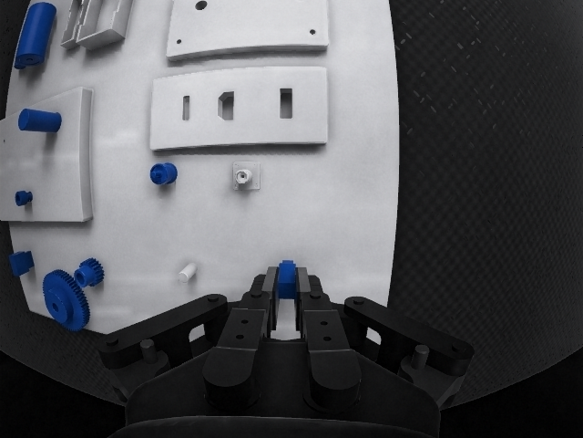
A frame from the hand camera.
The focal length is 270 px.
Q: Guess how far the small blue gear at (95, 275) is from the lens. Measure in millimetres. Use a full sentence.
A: The distance between the lens and the small blue gear at (95, 275) is 173 mm.
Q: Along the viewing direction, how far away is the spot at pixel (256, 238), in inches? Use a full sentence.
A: The z-distance from the camera to the spot at pixel (256, 238) is 7.0 in.
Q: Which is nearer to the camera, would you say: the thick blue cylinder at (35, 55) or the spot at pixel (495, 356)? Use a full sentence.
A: Comparing how far the thick blue cylinder at (35, 55) and the spot at pixel (495, 356) are from the camera, the nearer is the thick blue cylinder at (35, 55).
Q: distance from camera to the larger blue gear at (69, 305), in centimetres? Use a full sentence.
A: Measured from the camera, the larger blue gear at (69, 305) is 17.7 cm away.
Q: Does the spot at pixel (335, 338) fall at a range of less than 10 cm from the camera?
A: yes
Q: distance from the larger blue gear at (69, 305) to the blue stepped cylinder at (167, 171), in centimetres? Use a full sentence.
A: The real-world distance between the larger blue gear at (69, 305) and the blue stepped cylinder at (167, 171) is approximately 16.7 cm.
